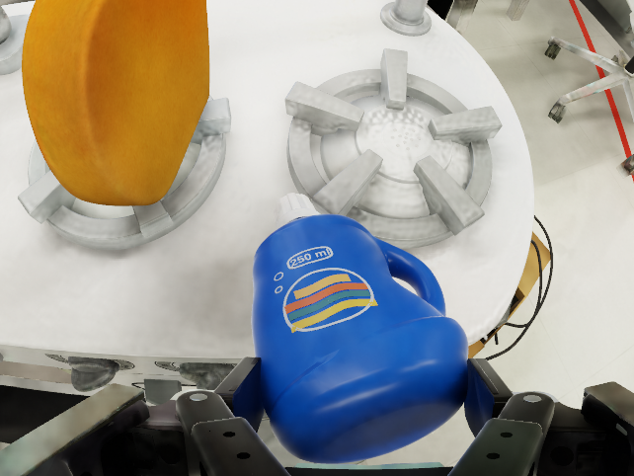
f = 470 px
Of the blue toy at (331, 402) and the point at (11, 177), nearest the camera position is the blue toy at (331, 402).
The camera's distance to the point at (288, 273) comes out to 16.9 cm.
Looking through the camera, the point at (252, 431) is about 8.6 cm away.
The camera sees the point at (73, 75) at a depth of 14.3 cm.
